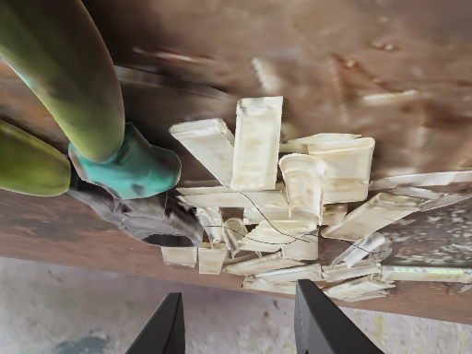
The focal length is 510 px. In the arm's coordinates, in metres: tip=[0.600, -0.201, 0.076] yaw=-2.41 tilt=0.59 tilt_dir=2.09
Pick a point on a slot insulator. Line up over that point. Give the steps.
Slot insulator: pixel (262, 137)
Where the gripper would land: (256, 136)
Error right in the image ≈ 0.002 m
Error up in the image ≈ -0.001 m
Image right, in the arm's axes = (cos(yaw), sin(yaw)) = (cos(-2.41), sin(-2.41)) = (-0.744, -0.668)
Image up, in the arm's axes = (-sin(yaw), cos(yaw)) = (0.668, -0.744)
Move = error right * image right + error up * image up = 0.002 * (-0.744, -0.668) + (-0.001) * (0.668, -0.744) = (-0.002, -0.001) m
Goal = tip + move = (0.600, -0.201) + (-0.002, -0.001) = (0.598, -0.202) m
Length of the move = sqrt((-0.002)^2 + (-0.001)^2) = 0.002 m
Already lined up (within 0.02 m)? 0.002 < 0.02, so yes
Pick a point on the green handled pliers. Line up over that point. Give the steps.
Green handled pliers: pixel (120, 190)
Where the gripper would land: (256, 136)
Error right in the image ≈ -0.038 m
Error up in the image ≈ -0.023 m
Image right, in the arm's axes = (cos(yaw), sin(yaw)) = (cos(-2.41), sin(-2.41)) = (-0.744, -0.668)
Image up, in the arm's axes = (-sin(yaw), cos(yaw)) = (0.668, -0.744)
Move = error right * image right + error up * image up = -0.038 * (-0.744, -0.668) + (-0.023) * (0.668, -0.744) = (0.013, 0.042) m
Goal = tip + move = (0.600, -0.201) + (0.013, 0.042) = (0.613, -0.159) m
Length of the move = sqrt(0.013^2 + 0.042^2) = 0.044 m
Already lined up (within 0.02 m)? 0.044 >= 0.02, so no
